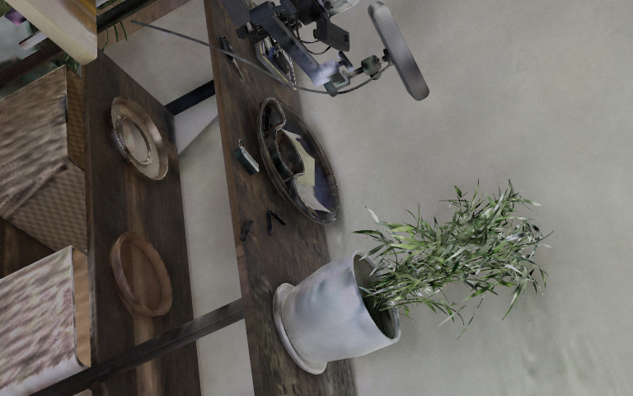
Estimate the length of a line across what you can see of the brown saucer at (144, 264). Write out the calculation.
True size: about 17.8 cm
Opposite edges: (121, 234), (161, 315)
Size in pixels = sqrt((161 - 121)^2 + (315 - 234)^2) = 90 px
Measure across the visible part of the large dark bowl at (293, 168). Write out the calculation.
True size: about 27.6 cm
Opposite edges: (264, 99), (326, 224)
Size in pixels = sqrt((326 - 264)^2 + (224 - 99)^2) = 140 px
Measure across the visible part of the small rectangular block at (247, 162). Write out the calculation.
True size: about 5.8 cm
Opposite edges: (237, 147), (255, 173)
Size in pixels = sqrt((255 - 237)^2 + (173 - 147)^2) = 32 px
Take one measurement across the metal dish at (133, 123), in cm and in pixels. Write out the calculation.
True size: about 20.3 cm
Opposite edges: (116, 97), (157, 180)
Size in pixels = sqrt((157 - 116)^2 + (180 - 97)^2) = 93 px
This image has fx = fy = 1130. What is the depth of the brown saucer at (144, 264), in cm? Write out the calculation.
Distance = focal length * true size / size in pixels = 1130 * 17.8 / 90 = 223.5 cm
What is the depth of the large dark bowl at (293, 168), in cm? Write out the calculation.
Distance = focal length * true size / size in pixels = 1130 * 27.6 / 140 = 222.8 cm
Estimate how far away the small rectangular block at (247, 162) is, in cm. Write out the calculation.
Distance = focal length * true size / size in pixels = 1130 * 5.8 / 32 = 204.8 cm
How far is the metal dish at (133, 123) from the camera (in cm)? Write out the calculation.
Distance = focal length * true size / size in pixels = 1130 * 20.3 / 93 = 246.7 cm
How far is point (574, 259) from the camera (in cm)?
201.2
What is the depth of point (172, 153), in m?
2.636
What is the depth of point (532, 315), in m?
2.002
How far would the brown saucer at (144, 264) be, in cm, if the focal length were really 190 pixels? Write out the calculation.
Distance = focal length * true size / size in pixels = 190 * 17.8 / 90 = 37.6 cm
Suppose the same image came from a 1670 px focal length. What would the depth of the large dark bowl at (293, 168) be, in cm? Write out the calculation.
Distance = focal length * true size / size in pixels = 1670 * 27.6 / 140 = 329.2 cm
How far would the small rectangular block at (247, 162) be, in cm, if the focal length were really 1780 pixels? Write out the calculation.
Distance = focal length * true size / size in pixels = 1780 * 5.8 / 32 = 322.6 cm
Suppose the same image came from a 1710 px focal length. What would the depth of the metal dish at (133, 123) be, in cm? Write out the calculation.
Distance = focal length * true size / size in pixels = 1710 * 20.3 / 93 = 373.3 cm
